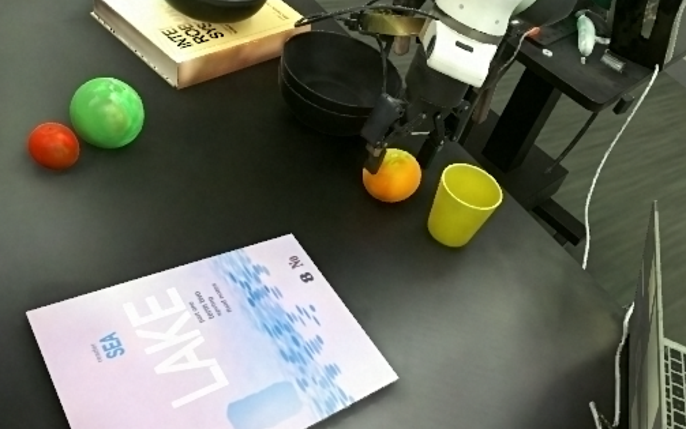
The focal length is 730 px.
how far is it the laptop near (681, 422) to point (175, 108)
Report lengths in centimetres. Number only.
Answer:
70.7
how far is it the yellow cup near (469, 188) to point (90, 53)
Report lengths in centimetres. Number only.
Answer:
51.9
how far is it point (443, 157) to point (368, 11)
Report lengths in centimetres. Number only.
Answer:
189.6
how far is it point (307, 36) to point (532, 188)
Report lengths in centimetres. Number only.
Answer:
112.4
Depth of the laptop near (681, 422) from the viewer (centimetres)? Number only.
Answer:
78.4
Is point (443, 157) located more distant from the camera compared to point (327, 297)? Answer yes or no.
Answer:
Yes
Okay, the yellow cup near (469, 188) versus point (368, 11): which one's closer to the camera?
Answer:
yellow cup near (469, 188)
